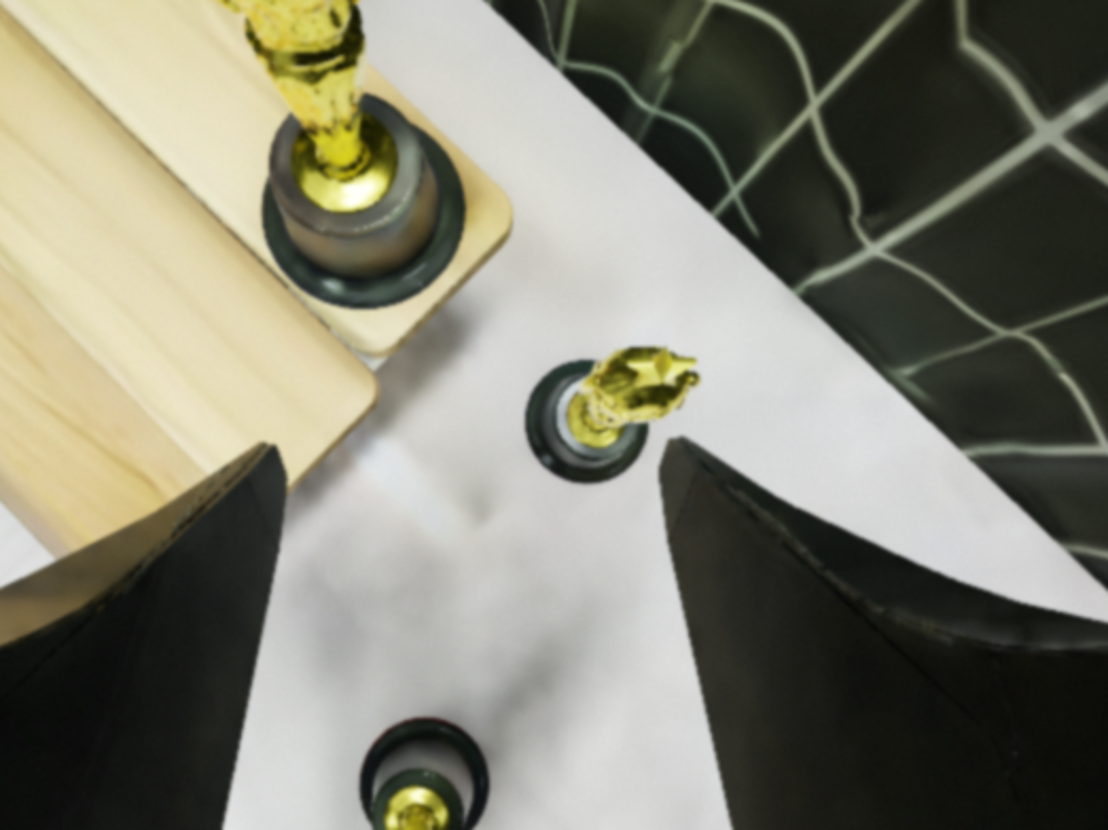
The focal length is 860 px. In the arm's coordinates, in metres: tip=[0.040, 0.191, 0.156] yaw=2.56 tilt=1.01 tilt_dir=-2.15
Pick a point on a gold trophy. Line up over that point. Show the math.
Gold trophy: pixel (634, 384)
Spot straight below the gripper: (482, 454)
Error right in the picture ~ 0.040 m
Error up in the picture ~ 0.014 m
Picture right, in the arm's axes = (cos(yaw), sin(yaw)) = (cos(2.56), sin(2.56)) = (-0.836, 0.549)
Picture up, in the arm's axes = (-sin(yaw), cos(yaw)) = (-0.549, -0.836)
Move = error right * picture right + error up * picture up = 0.040 * (-0.836, 0.549) + 0.014 * (-0.549, -0.836) = (-0.041, 0.010) m
New position = tip + move = (0.040, 0.191) + (-0.041, 0.010) = (-0.001, 0.201) m
Length of the move = sqrt((-0.041)**2 + 0.010**2) = 0.042 m
Lined up already (within 0.02 m)? 0.042 >= 0.02, so no
